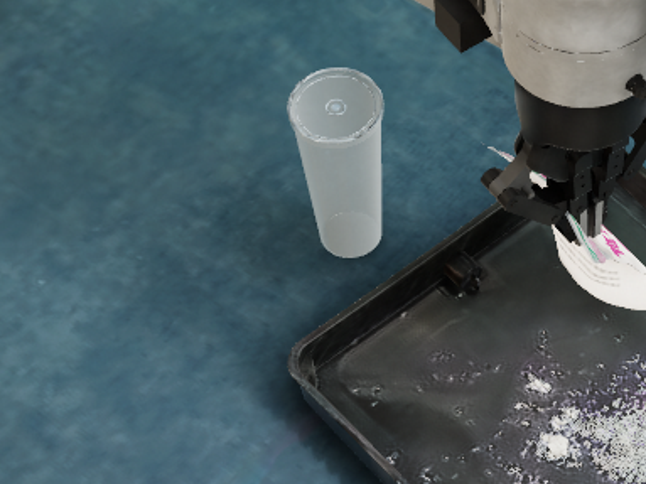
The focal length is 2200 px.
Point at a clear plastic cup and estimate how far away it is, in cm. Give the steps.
Pixel: (349, 171)
Edge pixels: (310, 197), (380, 188)
Size in pixels = sqrt((380 - 310)^2 + (197 - 188)^2) = 71 px
Physical size: about 4.6 cm
Distance = focal length * physical size / size in pixels = 2200 * 4.6 / 71 = 142.5 cm
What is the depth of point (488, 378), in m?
1.416
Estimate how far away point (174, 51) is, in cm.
160.4
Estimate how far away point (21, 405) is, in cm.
143.5
